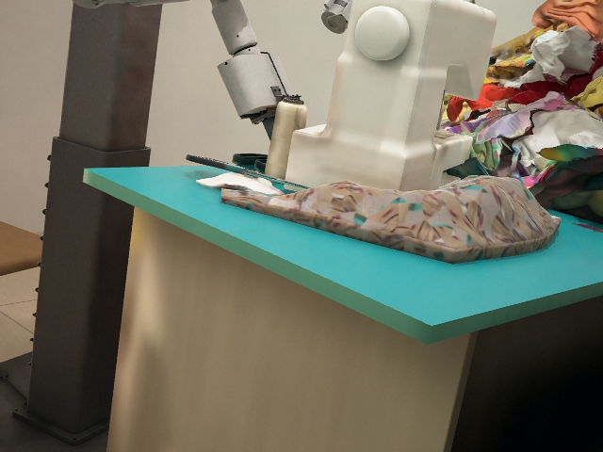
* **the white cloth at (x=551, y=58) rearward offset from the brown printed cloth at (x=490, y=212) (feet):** 2.4
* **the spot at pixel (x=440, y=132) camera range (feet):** 5.0
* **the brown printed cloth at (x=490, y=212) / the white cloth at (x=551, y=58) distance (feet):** 2.8
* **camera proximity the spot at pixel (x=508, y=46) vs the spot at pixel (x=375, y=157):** spot at pixel (x=375, y=157)
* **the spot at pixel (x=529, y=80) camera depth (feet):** 6.4
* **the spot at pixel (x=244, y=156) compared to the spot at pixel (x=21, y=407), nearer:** spot at pixel (x=244, y=156)
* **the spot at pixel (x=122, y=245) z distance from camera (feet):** 5.5
